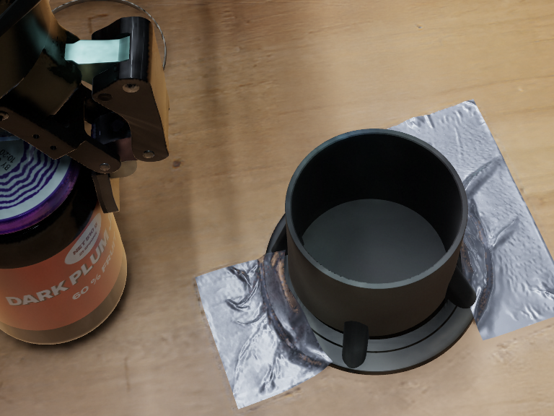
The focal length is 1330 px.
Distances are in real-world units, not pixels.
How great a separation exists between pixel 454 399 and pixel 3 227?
224mm

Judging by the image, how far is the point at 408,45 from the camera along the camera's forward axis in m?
0.702

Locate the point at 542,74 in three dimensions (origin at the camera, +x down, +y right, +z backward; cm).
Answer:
(-6.9, 13.8, -68.8)

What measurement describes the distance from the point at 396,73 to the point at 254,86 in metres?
0.074

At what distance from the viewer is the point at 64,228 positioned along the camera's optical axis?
1.750 ft

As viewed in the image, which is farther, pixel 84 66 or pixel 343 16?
pixel 343 16

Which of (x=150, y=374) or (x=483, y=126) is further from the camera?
(x=483, y=126)

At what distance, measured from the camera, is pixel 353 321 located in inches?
23.63

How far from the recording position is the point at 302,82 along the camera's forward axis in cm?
69.5

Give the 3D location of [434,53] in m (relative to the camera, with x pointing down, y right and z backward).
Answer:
(-0.081, 0.083, -0.698)

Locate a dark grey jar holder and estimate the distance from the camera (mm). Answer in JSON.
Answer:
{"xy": [344, 243], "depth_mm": 644}

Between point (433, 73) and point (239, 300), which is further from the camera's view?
point (433, 73)

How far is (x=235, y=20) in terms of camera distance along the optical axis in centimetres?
71.6

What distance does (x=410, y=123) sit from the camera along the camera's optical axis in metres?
0.679

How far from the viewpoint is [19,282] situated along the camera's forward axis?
1.802ft

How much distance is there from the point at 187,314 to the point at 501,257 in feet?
0.504

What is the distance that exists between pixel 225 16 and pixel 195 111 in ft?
0.203

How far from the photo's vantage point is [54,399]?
2.031ft
